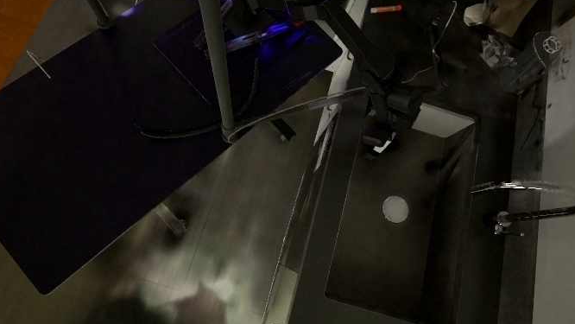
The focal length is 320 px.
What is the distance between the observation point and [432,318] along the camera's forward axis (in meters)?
1.090

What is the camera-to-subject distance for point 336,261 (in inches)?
46.61

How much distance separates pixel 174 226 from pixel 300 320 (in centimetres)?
99.6

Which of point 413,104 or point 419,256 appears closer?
point 413,104

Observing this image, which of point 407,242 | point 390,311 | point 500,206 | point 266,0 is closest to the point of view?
point 266,0

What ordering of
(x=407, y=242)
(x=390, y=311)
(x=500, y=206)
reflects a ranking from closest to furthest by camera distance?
(x=500, y=206) < (x=390, y=311) < (x=407, y=242)

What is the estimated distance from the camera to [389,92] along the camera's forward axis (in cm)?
77.7

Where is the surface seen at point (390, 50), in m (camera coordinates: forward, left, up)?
(1.186, -0.377, 0.407)

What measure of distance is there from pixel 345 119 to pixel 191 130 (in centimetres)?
51.1

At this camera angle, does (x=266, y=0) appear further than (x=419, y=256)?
No

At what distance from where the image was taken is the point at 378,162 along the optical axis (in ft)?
4.285

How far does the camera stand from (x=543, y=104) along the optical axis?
1.080 m

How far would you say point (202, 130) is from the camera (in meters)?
1.014

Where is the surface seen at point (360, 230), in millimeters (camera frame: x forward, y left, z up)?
(1225, -278, -260)

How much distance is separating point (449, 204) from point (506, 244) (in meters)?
0.217

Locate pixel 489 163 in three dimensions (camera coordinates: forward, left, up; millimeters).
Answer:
(1117, -694, -6)

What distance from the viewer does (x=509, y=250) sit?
3.346 feet

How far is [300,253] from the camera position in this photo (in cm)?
104.1

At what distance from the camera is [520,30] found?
1.284 metres

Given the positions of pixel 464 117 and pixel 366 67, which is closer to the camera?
pixel 366 67

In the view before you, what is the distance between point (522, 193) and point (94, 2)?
1461 mm

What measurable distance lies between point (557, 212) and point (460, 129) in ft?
1.699

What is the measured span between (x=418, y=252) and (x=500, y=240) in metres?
0.278
